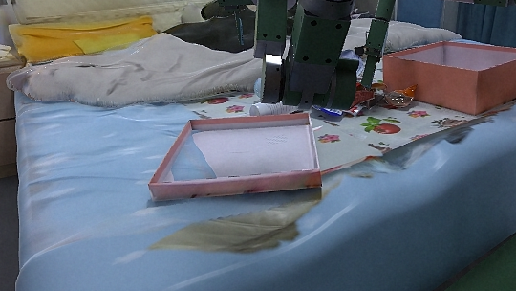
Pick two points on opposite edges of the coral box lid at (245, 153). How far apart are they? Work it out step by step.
True size ~ 30.8 cm
Edge pixels: (162, 161), (316, 148)
Apparent size = sqrt((316 - 162)**2 + (161 - 148)**2) = 155 px
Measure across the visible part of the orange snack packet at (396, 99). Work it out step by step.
True size ~ 8.1 cm
Edge pixels: (387, 102), (414, 94)
Apparent size = sqrt((414 - 387)**2 + (102 - 94)**2) = 28 px
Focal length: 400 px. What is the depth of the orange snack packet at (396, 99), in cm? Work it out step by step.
Depth = focal length * true size / apparent size = 400 * 8.1 / 28 = 115.7 cm
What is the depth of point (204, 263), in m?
0.543
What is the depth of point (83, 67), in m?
1.331
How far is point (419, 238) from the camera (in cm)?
74.1
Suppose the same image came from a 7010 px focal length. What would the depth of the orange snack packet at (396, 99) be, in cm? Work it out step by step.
Depth = focal length * true size / apparent size = 7010 * 8.1 / 28 = 2027.9 cm
